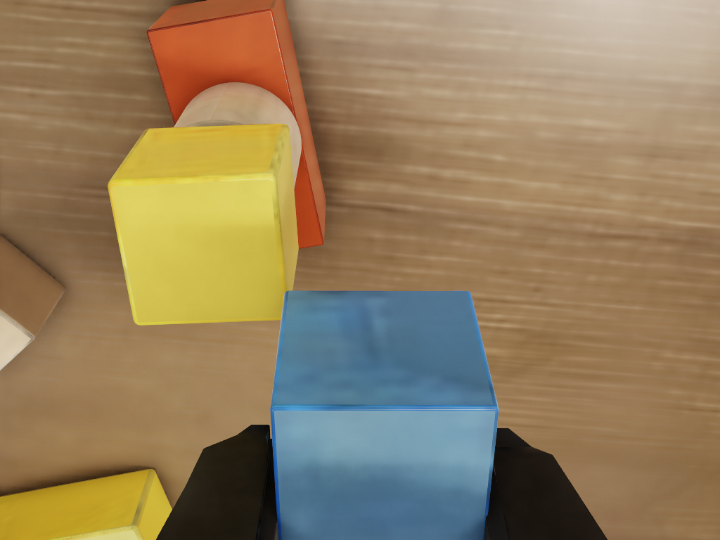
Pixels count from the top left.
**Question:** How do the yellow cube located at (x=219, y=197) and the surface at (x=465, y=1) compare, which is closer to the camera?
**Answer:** yellow cube located at (x=219, y=197)

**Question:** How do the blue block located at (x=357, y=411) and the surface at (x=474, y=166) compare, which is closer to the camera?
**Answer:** blue block located at (x=357, y=411)

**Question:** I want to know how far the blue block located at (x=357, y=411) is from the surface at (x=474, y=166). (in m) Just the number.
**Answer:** 0.139

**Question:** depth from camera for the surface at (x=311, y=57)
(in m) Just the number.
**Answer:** 0.217

